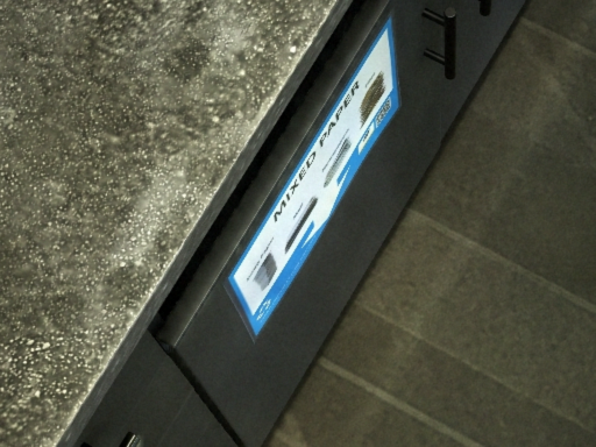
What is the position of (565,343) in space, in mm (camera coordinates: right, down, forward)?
(337, 152, 1903)

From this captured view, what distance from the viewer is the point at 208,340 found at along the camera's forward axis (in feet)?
4.366

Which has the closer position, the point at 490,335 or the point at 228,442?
the point at 228,442

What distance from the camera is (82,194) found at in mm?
1099

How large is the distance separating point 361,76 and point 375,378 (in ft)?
2.125

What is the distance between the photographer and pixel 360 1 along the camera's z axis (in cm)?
138.1

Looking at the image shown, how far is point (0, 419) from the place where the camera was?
3.459ft

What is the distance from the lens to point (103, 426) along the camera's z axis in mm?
1176

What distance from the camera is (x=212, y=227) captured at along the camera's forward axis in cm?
132.9

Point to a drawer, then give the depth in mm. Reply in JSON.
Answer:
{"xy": [144, 420], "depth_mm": 1281}

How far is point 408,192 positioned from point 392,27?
0.505 metres

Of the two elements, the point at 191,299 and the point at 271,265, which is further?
the point at 271,265

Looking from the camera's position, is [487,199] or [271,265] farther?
[487,199]

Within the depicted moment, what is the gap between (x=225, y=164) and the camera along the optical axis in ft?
3.598

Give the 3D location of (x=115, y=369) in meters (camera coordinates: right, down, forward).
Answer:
(-0.131, 0.105, 1.081)

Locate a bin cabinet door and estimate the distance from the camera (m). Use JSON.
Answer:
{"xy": [247, 286], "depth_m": 1.358}

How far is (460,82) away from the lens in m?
1.823

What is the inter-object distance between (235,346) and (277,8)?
41.4cm

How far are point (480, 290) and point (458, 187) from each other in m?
0.142
